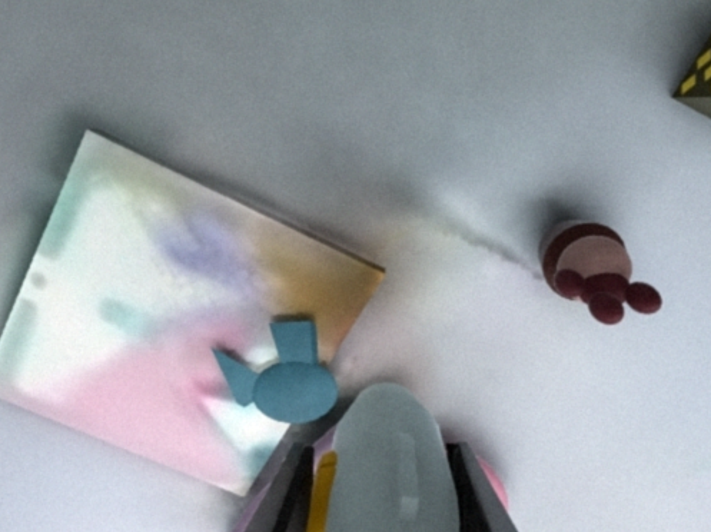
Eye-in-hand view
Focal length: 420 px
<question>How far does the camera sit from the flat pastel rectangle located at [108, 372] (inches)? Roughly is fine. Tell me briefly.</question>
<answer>Roughly 7 inches from the viewpoint.</answer>
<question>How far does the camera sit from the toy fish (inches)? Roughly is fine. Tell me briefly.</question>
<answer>Roughly 7 inches from the viewpoint.</answer>
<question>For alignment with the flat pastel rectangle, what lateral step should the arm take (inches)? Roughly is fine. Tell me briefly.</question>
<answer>Something like 5 inches left.</answer>
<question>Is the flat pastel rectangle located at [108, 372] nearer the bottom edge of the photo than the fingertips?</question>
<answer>No.</answer>
